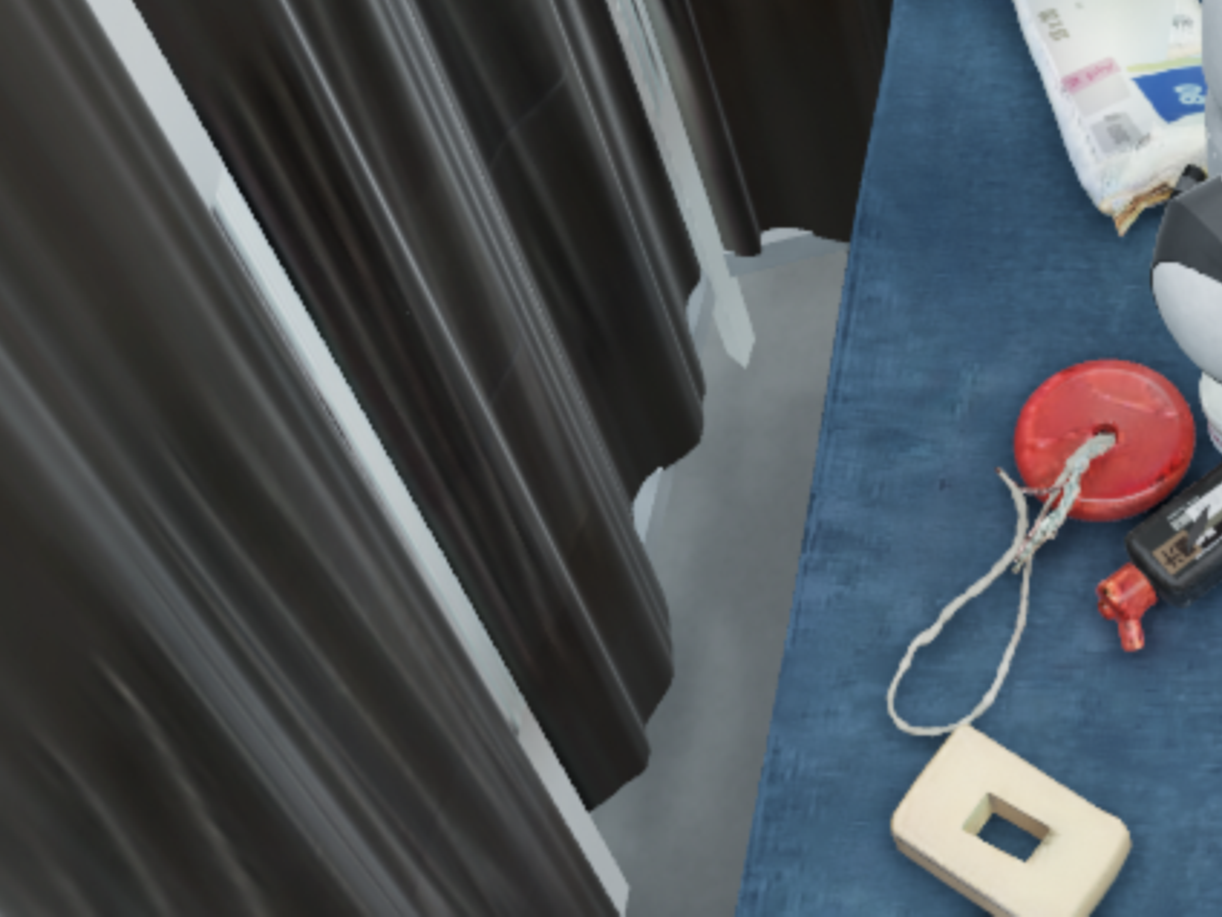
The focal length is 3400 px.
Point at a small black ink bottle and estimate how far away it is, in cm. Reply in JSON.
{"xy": [1191, 529], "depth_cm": 178.0}
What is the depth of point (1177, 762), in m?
1.750
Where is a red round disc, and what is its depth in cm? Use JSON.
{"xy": [1111, 494], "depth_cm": 180.8}
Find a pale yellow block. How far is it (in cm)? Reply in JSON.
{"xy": [1056, 886], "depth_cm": 169.2}
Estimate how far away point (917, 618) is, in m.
1.807
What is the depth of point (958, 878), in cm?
170.3
